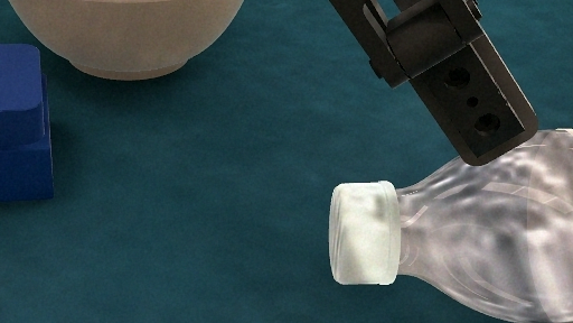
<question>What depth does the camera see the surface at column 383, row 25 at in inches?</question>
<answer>11.2in</answer>
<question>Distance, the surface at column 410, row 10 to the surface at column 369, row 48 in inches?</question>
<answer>0.9in</answer>
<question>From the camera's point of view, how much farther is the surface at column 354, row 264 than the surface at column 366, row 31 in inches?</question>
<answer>3.8in</answer>
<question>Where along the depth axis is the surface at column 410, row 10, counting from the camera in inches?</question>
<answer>11.1in</answer>
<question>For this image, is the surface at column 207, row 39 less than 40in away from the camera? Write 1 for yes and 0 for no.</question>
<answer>1</answer>
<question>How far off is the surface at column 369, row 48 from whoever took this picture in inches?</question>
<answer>10.3in</answer>
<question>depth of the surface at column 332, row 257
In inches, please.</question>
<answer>14.6in</answer>
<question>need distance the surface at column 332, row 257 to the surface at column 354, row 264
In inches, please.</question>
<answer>0.7in</answer>
